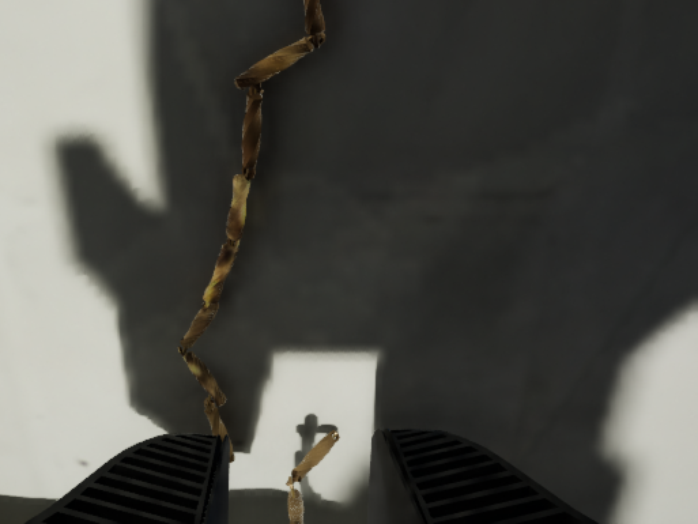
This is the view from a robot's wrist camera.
Shift the hand to face the spot at (212,308): how much over and up or down? 0.5 in to the left and 1.1 in up
Which horizontal and vertical shift centers the end effector on the spot at (221,425)? 0.5 in to the left and 0.1 in up
As viewed from the wrist camera, by how much is the spot at (197,374) above or below the gripper's line? 0.6 in up
So how far away from us is the spot at (212,308) in this picture? 5.8 in
How far away does the spot at (221,425) sit from the point where this was shot? 6.5 in
How far does the hand need to go straight ahead to be even with the spot at (197,374)? 0.6 in
